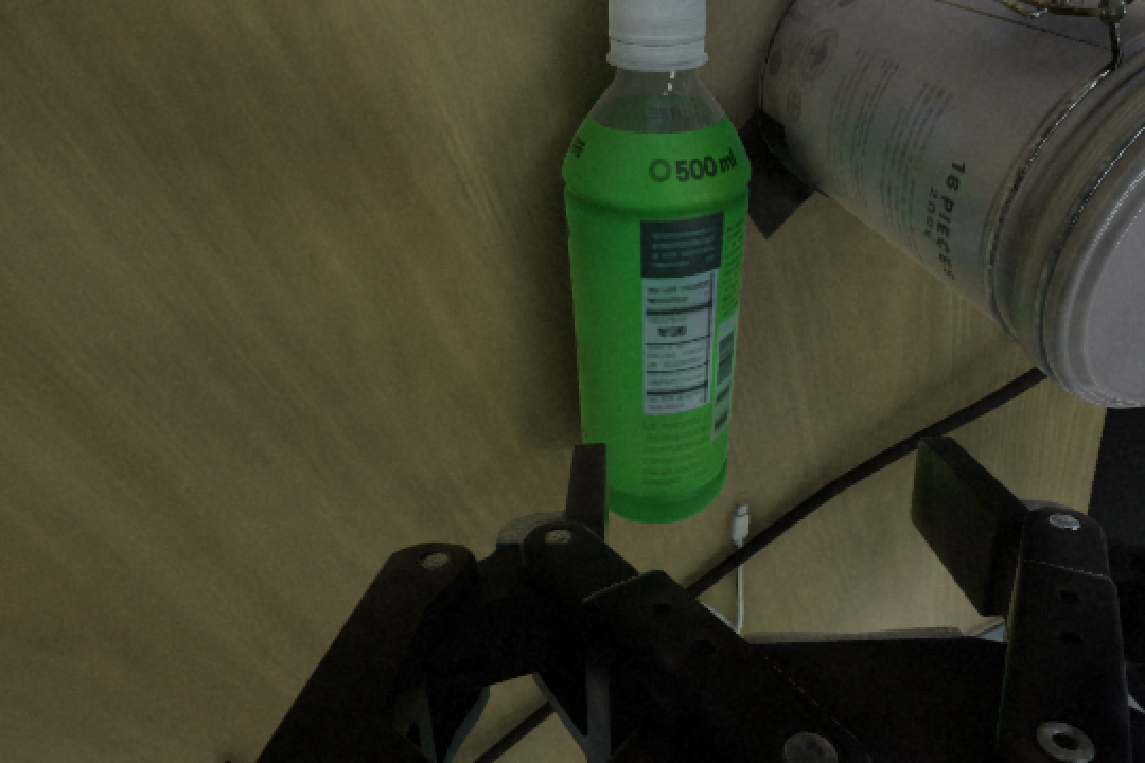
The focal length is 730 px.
How much distance lies between the green tea bottle near (681, 208) and the black cable near (768, 537), point to point? (in millimetres) Format: JSON -> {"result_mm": 258}
Tell me the width of the green tea bottle near (681, 208) in the real world. (in millimetres) Format: JSON -> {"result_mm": 62}
